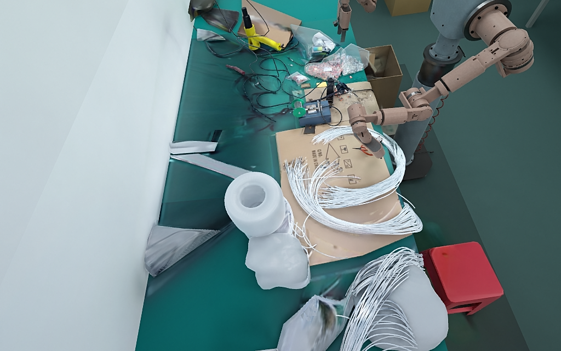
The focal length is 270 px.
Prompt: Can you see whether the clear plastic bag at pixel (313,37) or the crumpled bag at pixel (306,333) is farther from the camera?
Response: clear plastic bag

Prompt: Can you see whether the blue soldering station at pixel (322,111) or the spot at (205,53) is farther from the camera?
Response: spot at (205,53)

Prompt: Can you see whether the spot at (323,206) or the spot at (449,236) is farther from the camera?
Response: spot at (449,236)

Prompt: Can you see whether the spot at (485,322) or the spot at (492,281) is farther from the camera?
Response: spot at (485,322)

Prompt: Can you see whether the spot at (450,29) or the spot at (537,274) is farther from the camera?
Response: spot at (537,274)

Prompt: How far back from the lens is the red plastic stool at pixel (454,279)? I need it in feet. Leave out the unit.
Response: 4.3

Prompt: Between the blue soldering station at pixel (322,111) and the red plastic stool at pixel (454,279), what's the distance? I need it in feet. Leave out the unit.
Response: 3.5

